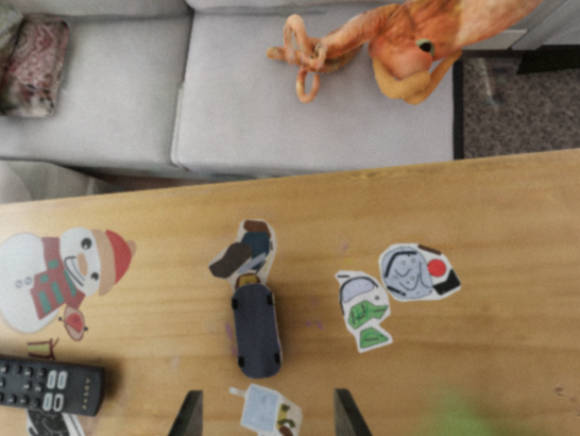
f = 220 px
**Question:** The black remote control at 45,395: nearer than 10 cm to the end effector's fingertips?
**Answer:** No

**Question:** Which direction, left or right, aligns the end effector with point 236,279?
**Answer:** Left

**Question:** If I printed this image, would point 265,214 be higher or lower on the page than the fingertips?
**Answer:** Higher

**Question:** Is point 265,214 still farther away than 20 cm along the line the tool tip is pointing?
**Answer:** No

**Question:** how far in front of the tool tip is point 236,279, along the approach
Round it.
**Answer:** About 9 cm

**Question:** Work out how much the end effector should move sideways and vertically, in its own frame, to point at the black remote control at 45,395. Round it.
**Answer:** 18 cm left, 5 cm down

